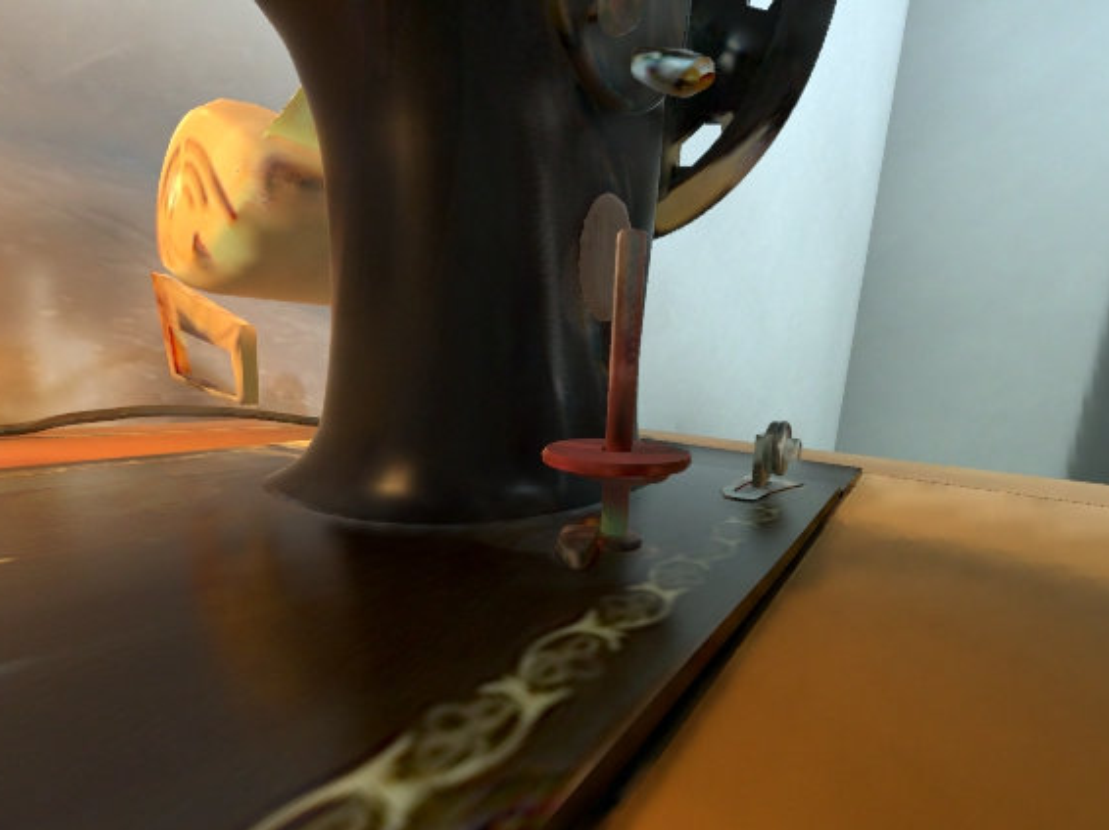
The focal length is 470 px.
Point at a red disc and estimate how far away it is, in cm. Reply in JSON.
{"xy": [561, 457], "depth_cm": 7.4}
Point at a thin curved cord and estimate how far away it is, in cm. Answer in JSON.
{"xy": [106, 414], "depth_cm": 18.5}
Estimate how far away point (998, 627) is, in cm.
6.7
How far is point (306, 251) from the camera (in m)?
0.14
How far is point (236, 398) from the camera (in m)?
0.14
